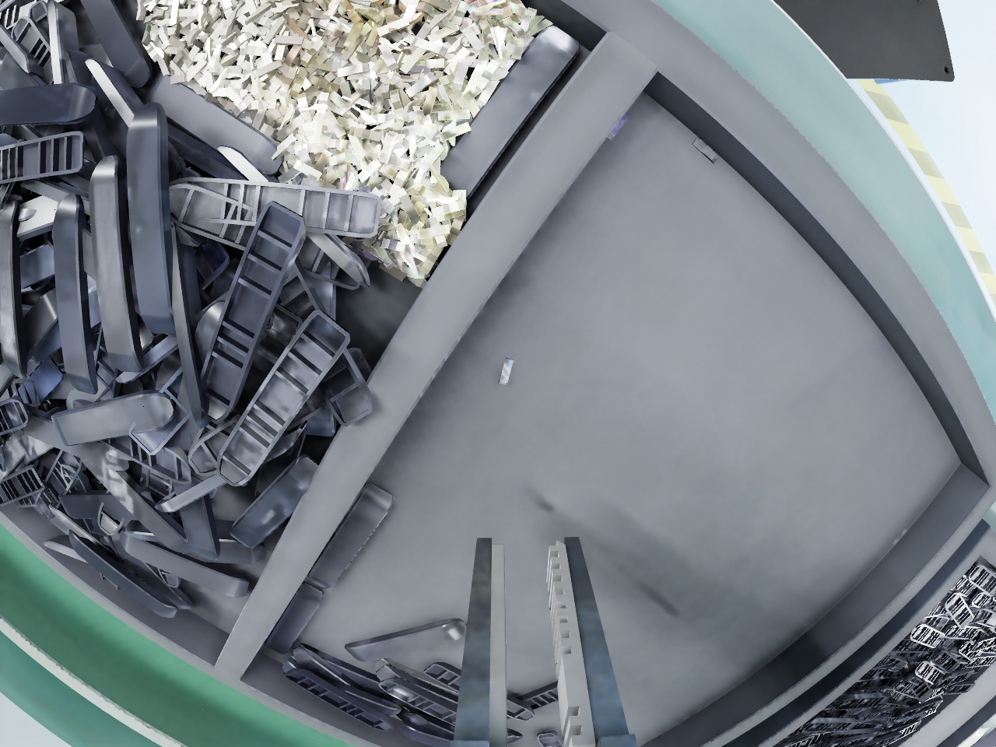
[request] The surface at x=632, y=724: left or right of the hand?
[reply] Right
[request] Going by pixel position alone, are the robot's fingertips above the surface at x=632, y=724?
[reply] Yes
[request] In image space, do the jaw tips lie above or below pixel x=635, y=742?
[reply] Above
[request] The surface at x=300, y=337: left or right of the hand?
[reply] Left
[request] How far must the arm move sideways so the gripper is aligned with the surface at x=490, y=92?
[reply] 9 mm to the left
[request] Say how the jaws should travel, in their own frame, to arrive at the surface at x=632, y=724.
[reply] 66 mm to the right, then 176 mm down, then 43 mm forward
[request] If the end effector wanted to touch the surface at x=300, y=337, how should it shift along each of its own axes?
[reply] 54 mm to the left, then 52 mm up, then 16 mm forward
